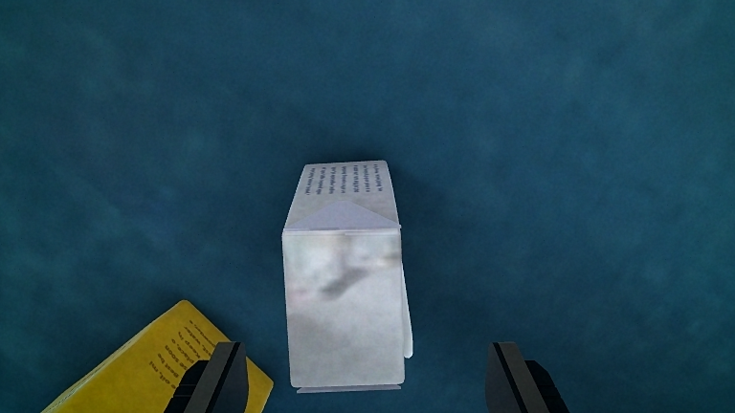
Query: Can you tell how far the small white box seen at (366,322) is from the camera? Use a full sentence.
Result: From where the picture was taken, the small white box seen at (366,322) is about 17.7 centimeters away.
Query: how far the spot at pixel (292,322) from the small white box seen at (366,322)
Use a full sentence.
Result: Going straight from the spot at pixel (292,322) to the small white box seen at (366,322) covers 2.6 centimeters.
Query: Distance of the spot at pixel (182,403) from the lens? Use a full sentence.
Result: From the lens, the spot at pixel (182,403) is about 12.5 centimeters away.
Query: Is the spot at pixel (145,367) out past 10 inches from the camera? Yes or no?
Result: no
